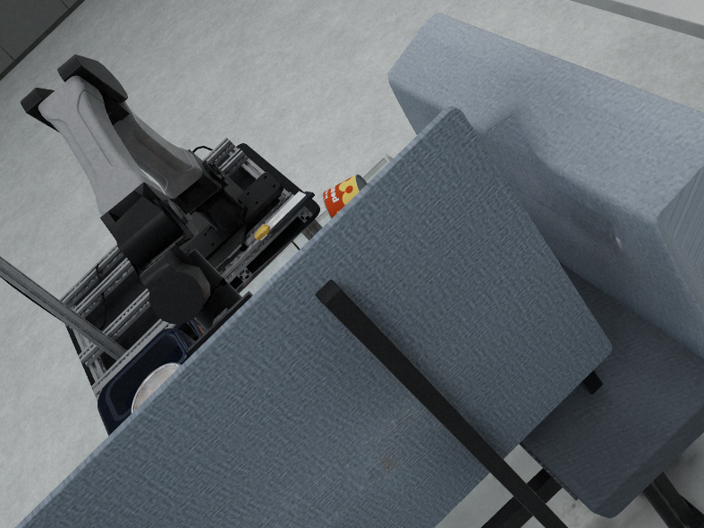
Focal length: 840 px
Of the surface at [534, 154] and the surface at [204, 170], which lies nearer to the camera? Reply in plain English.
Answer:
The surface at [534, 154] is nearer.
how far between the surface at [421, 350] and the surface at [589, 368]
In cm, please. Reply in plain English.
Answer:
About 26.4 centimetres apart.
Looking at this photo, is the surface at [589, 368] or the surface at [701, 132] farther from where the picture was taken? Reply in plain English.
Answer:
Looks like the surface at [589, 368].
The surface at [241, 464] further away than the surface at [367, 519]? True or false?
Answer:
False.
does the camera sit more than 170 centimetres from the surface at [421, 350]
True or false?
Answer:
False.
